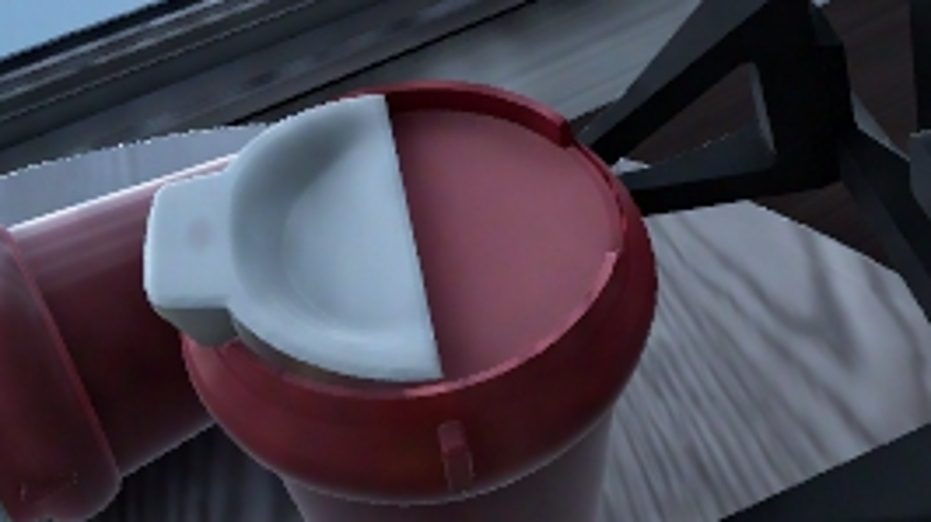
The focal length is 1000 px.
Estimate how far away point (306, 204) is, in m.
0.18
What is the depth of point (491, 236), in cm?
17.7
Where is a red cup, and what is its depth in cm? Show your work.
Pixel: (477, 303)
Opposite edges: (273, 469), (654, 260)
Size in pixels = √((654 − 273)² + (469 − 260)²) = 435 px
Real size ≈ 7.2 cm
Distance = focal length × real size / size in pixels = 1000 × 7.2 / 435 = 16.6 cm
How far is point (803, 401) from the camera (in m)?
0.30
